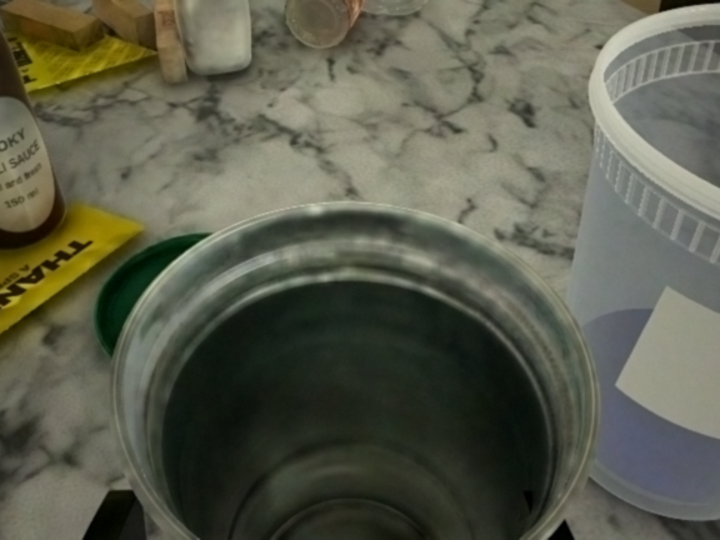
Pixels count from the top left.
**Question:** Identify whichever of the yellow leaflet at (1, 279) and the yellow packet at (103, 54) lies farther from the camera.
**Answer:** the yellow packet

**Question:** From the yellow leaflet at (1, 279), how far is the yellow packet at (103, 54)?
**Answer:** approximately 8.3 inches

**Question:** Please estimate how far the wooden block at (40, 21) lies from the spot at pixel (455, 358).
**Answer:** approximately 16.7 inches

**Question:** What's the z-distance of the spot at pixel (231, 309) from the camera?
**Answer:** approximately 7.0 inches

**Question:** Need depth of the spot at pixel (34, 363) from the camera.
**Answer:** approximately 11.6 inches

**Question:** Which of the two, the wooden block at (40, 21) or the spot at pixel (405, 226), is further from the camera?
**Answer:** the wooden block at (40, 21)

**Question:** Please give distance of the spot at pixel (231, 309) from the spot at pixel (375, 199).
**Answer:** approximately 8.1 inches

**Question:** Is it the spot at pixel (418, 438) or the spot at pixel (141, 326) that's farther from the camera?
**Answer:** the spot at pixel (418, 438)

